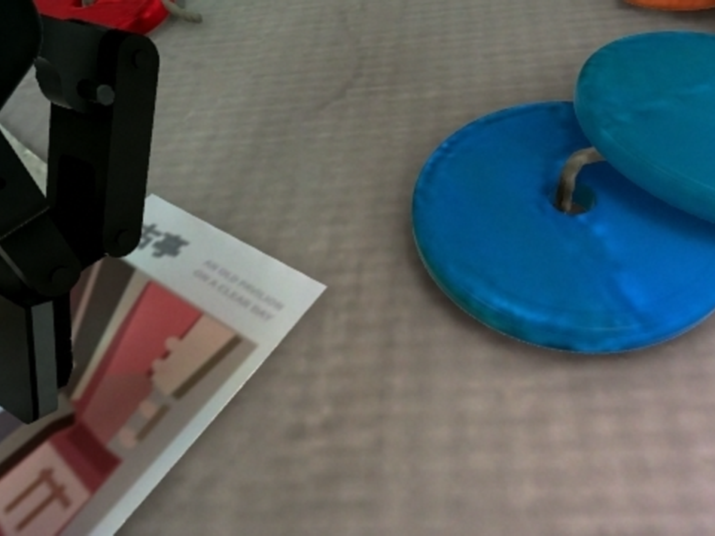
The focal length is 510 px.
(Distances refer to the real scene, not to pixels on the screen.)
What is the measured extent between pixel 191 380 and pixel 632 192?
0.510 feet

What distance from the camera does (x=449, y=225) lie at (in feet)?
0.55

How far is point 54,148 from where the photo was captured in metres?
0.15

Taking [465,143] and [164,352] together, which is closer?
[164,352]

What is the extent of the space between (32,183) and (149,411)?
2.87 inches

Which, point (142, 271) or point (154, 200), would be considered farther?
point (154, 200)

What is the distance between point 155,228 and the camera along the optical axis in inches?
8.00

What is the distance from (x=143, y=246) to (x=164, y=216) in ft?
0.05

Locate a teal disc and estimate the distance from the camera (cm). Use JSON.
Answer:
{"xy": [682, 104], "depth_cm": 16.8}

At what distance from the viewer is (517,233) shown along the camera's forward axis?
6.34 inches

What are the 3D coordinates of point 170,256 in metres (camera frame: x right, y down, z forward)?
(-0.068, -0.004, 0.193)

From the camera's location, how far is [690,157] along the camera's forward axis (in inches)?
5.86

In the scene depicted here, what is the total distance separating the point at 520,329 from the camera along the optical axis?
143 millimetres

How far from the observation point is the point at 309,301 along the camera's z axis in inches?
6.72

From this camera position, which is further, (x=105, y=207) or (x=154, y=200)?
(x=154, y=200)

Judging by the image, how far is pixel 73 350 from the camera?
0.572ft

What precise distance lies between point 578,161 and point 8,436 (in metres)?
0.20

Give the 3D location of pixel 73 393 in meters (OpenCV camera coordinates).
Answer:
(-0.087, 0.039, 0.164)
